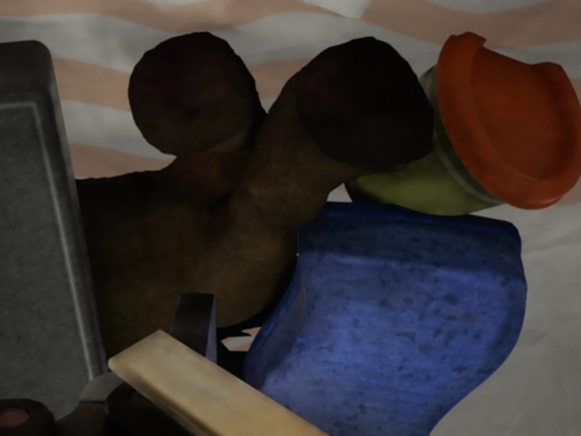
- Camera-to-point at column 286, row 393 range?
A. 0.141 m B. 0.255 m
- B
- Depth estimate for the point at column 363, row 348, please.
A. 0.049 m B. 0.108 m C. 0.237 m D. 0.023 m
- C
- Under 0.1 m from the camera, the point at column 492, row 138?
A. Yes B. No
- B
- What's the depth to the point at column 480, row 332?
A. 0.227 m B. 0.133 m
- A
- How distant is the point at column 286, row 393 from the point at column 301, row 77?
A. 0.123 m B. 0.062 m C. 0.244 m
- A
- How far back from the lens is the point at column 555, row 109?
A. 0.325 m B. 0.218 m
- B
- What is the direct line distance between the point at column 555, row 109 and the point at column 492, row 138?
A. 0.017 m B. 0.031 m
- B
